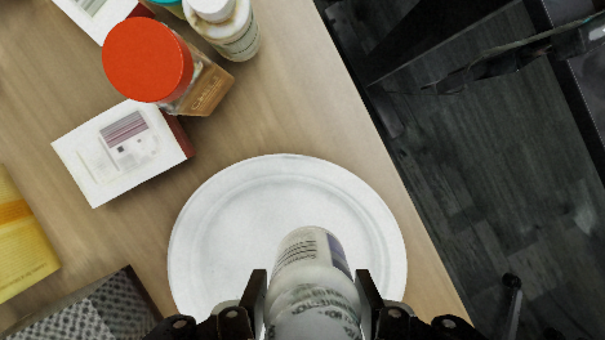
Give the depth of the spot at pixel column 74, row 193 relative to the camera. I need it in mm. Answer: 276 millimetres
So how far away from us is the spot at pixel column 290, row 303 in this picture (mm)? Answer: 113 millimetres
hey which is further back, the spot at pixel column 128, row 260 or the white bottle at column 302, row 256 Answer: The spot at pixel column 128, row 260
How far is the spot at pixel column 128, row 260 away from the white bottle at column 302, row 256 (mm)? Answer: 227 millimetres
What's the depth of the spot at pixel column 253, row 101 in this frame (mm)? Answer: 265 millimetres
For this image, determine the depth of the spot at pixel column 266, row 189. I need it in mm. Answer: 276 millimetres
